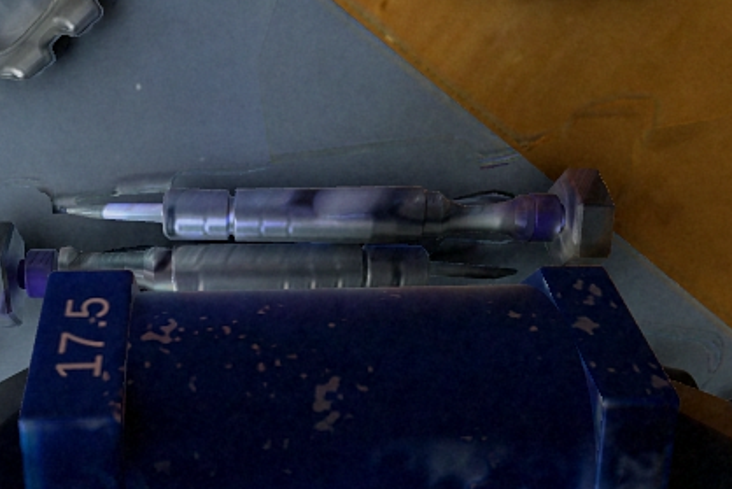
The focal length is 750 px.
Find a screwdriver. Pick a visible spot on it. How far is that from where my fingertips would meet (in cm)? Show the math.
Where the fingertips would meet: at (307, 389), depth ~ 11.2 cm
Screwdriver: at (577, 230), depth ~ 14.3 cm
Ahead = object depth - fingertip depth = 14.3 - 11.2 = 3.1 cm
Right of the fingertips ~ 5.3 cm
Down from the fingertips ~ -2.6 cm
Straight-line distance = sqrt(ahead**2 + right**2 + down**2) = sqrt(3.1**2 + 5.3**2 + (-2.6)**2) = 6.7 cm
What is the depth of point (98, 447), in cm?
7.6
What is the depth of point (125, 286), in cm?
8.9
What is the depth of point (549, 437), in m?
0.08
